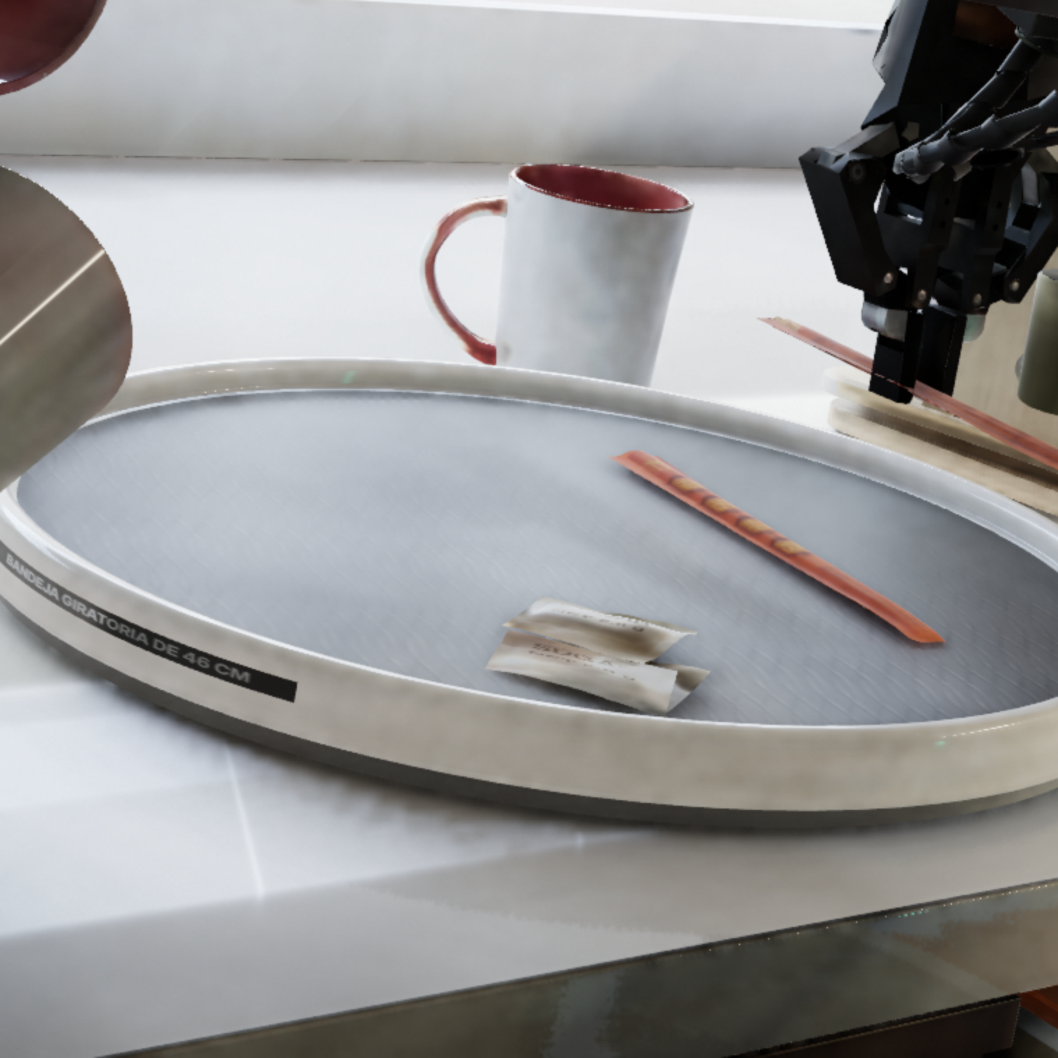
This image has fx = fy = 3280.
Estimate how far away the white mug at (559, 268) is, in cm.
153.1
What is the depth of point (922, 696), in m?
1.167
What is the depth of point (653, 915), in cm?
100.0
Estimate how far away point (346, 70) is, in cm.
204.3
